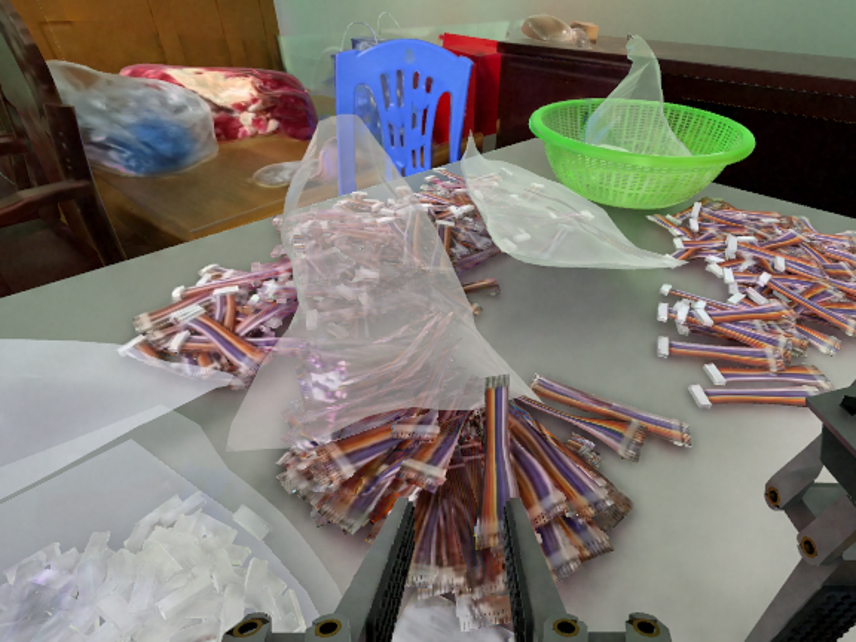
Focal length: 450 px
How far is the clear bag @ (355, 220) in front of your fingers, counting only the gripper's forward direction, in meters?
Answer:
About 0.144 m, forward only.
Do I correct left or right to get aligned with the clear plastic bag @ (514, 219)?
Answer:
Hmm, right.
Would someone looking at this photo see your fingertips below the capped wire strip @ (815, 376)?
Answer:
Yes.
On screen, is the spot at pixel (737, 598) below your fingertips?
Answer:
Yes.
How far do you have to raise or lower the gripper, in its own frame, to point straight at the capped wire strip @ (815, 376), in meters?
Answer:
You'd move 0.035 m up.
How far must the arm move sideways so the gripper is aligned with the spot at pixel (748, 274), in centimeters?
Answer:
From here, 29.4 cm right.
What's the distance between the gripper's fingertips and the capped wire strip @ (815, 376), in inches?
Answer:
13.6 in, roughly.
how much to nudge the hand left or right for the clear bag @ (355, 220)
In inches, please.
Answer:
3.2 in left, approximately.
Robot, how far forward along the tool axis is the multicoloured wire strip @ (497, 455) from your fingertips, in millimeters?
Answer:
About 66 mm along the axis.
